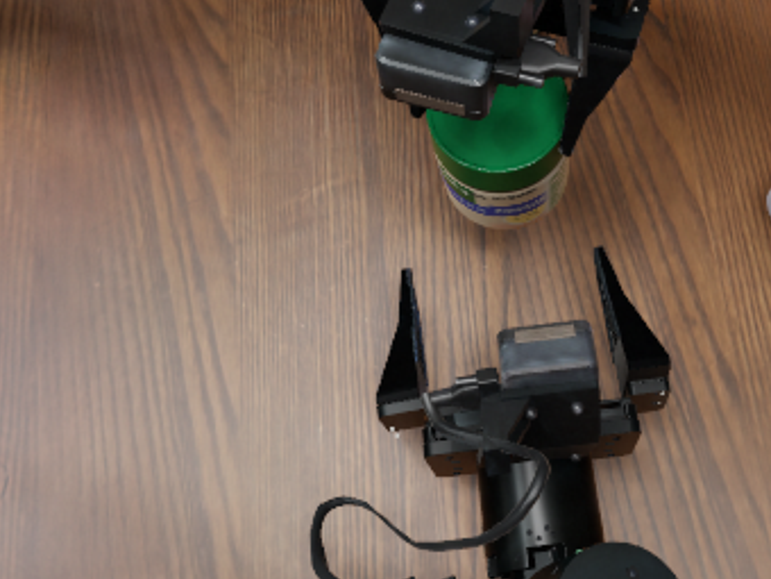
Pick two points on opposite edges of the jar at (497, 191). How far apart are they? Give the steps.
Physical size: about 6.0 cm
Endpoints: (446, 191), (564, 191)
Apparent size = 564 - 446 = 118 px
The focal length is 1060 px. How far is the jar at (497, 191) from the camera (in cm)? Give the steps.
Distance = focal length * physical size / apparent size = 1060 * 6.0 / 118 = 53.9 cm
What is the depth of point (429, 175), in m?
0.65
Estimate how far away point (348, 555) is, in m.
0.57
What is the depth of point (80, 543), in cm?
57.4
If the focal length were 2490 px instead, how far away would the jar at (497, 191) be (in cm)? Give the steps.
Distance = focal length * physical size / apparent size = 2490 * 6.0 / 118 = 126.6 cm
